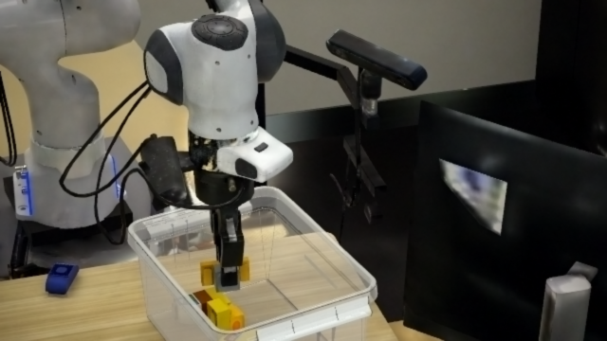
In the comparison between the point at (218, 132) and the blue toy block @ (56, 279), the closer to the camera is the point at (218, 132).
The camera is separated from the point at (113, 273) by 7.1 feet.
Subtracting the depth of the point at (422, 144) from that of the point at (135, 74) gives 3.7 feet.
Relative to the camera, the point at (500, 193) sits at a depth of 6.0 feet.
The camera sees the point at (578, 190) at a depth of 5.8 feet.
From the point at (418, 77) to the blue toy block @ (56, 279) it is 2.0 feet.
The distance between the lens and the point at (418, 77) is 6.8 feet.
